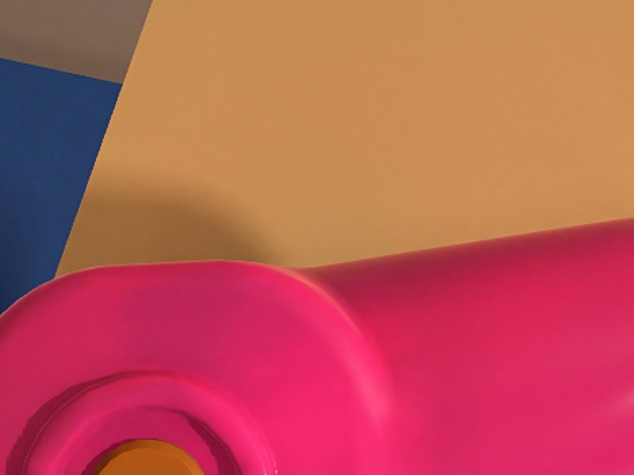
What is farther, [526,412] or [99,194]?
[99,194]

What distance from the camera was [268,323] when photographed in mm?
81

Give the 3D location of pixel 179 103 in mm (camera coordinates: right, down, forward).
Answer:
(-21, -21, 155)

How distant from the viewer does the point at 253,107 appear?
0.15 m

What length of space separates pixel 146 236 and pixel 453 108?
2.00 inches

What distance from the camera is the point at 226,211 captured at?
0.15 m

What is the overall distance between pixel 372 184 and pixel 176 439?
2.98 inches

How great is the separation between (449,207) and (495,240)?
0.173 ft

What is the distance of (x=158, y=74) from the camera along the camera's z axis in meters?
0.16

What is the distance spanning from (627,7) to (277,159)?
0.06 meters

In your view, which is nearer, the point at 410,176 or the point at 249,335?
the point at 249,335

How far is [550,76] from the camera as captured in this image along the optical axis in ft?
0.51

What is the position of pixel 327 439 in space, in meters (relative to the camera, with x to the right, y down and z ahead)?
(0.001, 0.016, 0.080)

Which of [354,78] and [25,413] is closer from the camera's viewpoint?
[25,413]

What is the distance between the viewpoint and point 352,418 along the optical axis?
80 mm

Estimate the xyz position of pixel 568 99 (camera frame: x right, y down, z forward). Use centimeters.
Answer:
(3.9, -2.2, 15.4)

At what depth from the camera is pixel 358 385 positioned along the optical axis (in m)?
0.08

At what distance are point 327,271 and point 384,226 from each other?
2.08 inches

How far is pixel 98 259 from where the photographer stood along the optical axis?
5.76 inches

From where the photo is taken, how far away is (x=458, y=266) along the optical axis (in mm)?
91
